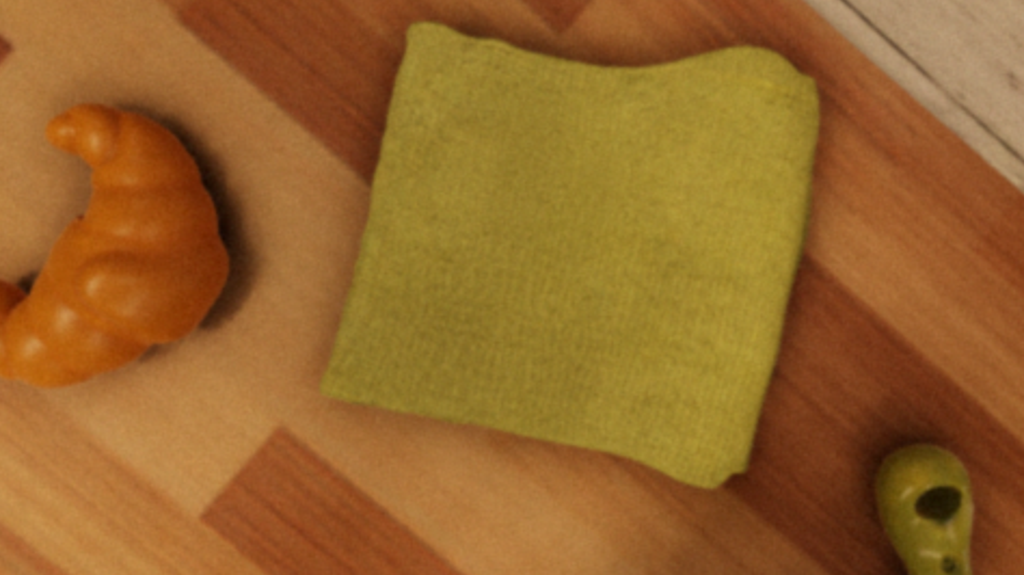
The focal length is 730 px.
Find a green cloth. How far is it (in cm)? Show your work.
Position in the image: (506, 208)
Endpoints: (374, 182), (792, 282)
Span in the image = √((792 − 374)² + (282 − 182)²) = 430 px
Actual span ≈ 10.3 cm
Depth = focal length × actual span ÷ span in the image = 730 × 10.3 ÷ 430 = 17.5 cm
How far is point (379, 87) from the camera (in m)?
0.181
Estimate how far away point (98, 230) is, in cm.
15.7
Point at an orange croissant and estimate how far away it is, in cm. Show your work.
Position in the image: (141, 225)
Endpoints: (49, 388), (169, 131)
Span in the image = √((169 − 49)² + (388 − 131)²) = 284 px
Actual span ≈ 6.3 cm
Depth = focal length × actual span ÷ span in the image = 730 × 6.3 ÷ 284 = 16.2 cm
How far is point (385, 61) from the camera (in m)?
0.181
